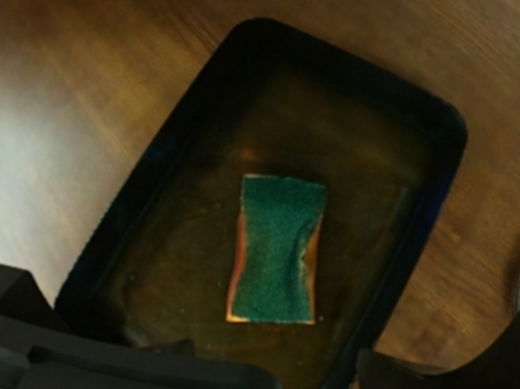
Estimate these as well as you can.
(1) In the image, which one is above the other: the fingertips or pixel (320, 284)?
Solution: pixel (320, 284)
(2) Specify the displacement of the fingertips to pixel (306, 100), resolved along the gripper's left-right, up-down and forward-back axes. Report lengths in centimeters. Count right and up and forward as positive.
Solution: [+1.5, +6.4, +18.1]
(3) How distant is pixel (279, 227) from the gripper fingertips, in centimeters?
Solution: 9.9
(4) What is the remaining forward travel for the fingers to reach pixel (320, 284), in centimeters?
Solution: 9.4
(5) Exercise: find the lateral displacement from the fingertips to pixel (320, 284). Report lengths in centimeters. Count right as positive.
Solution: +2.5
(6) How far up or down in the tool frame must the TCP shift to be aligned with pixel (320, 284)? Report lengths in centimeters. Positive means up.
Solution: -3.9
